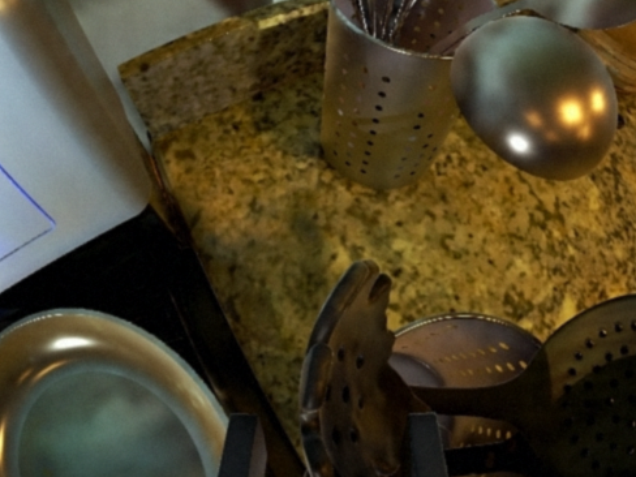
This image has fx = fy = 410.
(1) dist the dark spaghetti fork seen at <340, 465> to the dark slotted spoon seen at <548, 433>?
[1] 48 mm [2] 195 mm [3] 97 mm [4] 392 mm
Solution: [3]
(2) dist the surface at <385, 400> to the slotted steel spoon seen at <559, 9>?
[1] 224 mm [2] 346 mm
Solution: [1]
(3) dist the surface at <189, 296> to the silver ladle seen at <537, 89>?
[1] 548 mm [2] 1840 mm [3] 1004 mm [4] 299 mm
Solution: [4]
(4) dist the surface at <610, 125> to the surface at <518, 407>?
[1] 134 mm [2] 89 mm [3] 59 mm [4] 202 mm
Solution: [1]
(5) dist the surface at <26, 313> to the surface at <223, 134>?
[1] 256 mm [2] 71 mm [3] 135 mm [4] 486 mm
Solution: [1]
